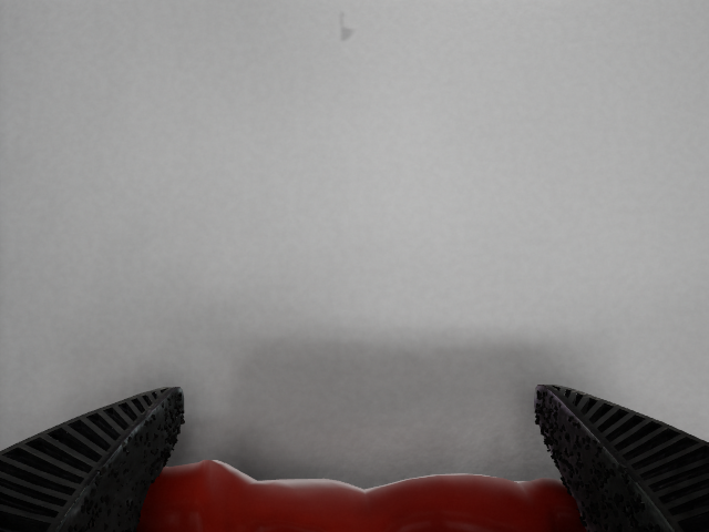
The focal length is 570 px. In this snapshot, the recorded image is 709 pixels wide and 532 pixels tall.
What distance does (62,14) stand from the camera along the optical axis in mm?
178

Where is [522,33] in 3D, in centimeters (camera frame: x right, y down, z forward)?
(5.2, -7.2, 17.7)

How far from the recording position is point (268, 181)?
0.570 ft

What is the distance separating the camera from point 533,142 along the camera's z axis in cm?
17.4

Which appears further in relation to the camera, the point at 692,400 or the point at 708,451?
the point at 692,400

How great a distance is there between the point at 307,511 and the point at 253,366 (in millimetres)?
50

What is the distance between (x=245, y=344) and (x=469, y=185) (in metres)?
0.082

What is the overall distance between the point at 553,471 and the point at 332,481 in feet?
0.213

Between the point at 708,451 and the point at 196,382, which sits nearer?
the point at 708,451

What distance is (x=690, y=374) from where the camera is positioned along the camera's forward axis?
0.553ft

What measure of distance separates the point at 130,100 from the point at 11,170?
0.041 metres

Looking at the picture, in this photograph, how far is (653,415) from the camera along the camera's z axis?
0.168 metres

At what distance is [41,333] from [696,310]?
19.4 cm

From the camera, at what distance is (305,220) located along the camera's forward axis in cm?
17.3

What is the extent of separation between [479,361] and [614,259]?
0.051 meters

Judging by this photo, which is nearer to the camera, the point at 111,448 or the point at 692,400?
the point at 111,448

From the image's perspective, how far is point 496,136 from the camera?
0.572 feet

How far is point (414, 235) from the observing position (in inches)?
6.78

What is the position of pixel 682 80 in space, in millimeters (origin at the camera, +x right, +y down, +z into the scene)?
(100, -57, 176)

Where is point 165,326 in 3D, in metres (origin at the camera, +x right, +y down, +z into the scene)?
(-0.056, 0.018, 0.170)

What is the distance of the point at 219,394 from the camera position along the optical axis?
169 millimetres
